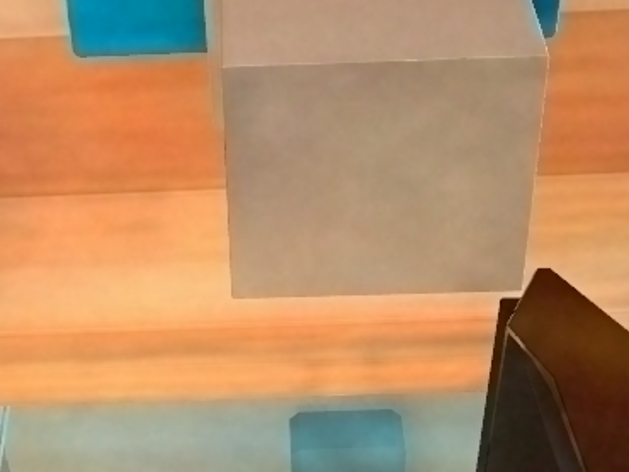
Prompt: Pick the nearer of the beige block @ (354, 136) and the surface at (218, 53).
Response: The beige block @ (354, 136).

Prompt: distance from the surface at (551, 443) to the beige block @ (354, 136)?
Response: Around 44 millimetres.

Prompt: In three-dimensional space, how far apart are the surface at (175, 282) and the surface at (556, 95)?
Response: Around 70 millimetres.

